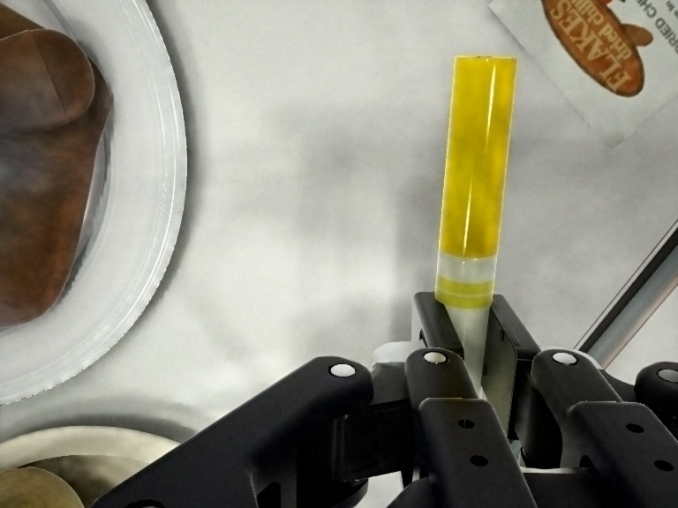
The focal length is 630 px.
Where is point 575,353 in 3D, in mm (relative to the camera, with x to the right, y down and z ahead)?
(48, 20, 127)

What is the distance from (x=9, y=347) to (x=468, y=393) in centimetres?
17.1

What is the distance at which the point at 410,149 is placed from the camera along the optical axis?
204 millimetres

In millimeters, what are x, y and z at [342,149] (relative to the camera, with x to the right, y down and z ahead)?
(1, -34, 204)

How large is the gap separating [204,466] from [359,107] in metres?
0.137

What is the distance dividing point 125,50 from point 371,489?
0.591ft

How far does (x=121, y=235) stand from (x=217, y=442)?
0.124 m

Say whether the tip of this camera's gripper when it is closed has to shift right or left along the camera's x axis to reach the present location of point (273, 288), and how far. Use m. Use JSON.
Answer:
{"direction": "left", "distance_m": 0.054}

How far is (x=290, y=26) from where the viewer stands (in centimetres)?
19.2

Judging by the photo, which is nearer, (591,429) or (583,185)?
(591,429)

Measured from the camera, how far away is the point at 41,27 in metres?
0.180

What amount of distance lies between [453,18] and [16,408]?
0.206 m

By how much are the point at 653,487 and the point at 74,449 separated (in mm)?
194

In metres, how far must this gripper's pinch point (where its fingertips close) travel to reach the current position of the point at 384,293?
0.052

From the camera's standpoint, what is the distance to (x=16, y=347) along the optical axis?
21.5 centimetres

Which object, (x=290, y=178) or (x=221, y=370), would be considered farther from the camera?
(x=221, y=370)

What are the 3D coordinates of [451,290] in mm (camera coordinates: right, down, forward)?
(28, 9, 154)

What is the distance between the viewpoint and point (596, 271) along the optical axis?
218mm

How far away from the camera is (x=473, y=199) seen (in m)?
0.146

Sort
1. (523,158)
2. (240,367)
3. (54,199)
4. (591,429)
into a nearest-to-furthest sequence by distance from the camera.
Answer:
(591,429)
(54,199)
(523,158)
(240,367)

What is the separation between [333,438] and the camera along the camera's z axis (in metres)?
0.117

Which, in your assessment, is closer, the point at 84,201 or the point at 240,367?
the point at 84,201

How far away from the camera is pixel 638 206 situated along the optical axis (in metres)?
0.211

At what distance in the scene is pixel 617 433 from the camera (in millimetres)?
93

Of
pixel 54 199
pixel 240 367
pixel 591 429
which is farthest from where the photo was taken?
pixel 240 367

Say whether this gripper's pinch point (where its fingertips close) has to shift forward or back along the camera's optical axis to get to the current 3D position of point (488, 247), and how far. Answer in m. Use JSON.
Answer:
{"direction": "back", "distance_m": 0.021}

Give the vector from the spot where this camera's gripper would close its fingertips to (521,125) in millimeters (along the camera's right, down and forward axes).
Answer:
(27, -61, 32)
